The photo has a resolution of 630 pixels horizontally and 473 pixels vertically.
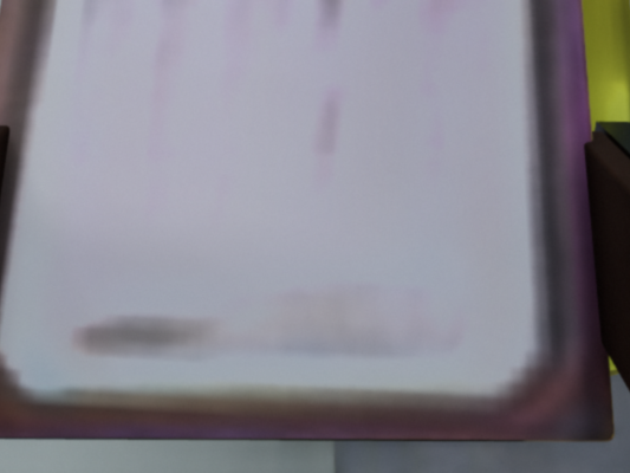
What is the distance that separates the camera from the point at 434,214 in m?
0.075

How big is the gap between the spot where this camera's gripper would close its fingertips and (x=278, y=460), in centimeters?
13.0

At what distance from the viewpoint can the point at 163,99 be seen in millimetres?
78

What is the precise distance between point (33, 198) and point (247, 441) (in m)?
0.137

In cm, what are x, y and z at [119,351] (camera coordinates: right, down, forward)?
(-1.8, 1.1, 7.1)

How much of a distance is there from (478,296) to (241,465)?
0.462ft

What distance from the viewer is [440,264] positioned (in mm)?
73

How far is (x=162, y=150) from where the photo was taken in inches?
3.03

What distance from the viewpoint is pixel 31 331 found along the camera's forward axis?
0.072 metres

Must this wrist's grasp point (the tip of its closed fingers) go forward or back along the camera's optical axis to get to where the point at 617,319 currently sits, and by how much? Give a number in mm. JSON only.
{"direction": "back", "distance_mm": 17}

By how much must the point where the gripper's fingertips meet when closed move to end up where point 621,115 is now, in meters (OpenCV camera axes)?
(0.040, -0.010, 0.010)

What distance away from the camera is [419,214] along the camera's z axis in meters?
0.075

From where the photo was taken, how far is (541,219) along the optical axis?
75 mm

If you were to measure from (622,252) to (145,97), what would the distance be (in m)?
0.048

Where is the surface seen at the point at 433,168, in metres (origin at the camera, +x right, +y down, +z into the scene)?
(0.012, -0.007, 0.076)

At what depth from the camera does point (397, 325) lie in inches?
2.83

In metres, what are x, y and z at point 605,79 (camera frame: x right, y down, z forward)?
(0.036, -0.020, 0.096)

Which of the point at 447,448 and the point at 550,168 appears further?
the point at 447,448

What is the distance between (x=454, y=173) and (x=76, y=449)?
15.6 centimetres

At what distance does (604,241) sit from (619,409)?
15.0 cm

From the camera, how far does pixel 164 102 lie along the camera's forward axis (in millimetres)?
78

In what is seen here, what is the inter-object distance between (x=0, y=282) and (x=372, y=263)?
0.035 metres

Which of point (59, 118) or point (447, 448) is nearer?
point (59, 118)

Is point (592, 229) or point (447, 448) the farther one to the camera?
point (447, 448)

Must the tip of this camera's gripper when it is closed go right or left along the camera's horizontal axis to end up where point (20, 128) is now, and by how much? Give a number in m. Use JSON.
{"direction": "left", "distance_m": 0.027}
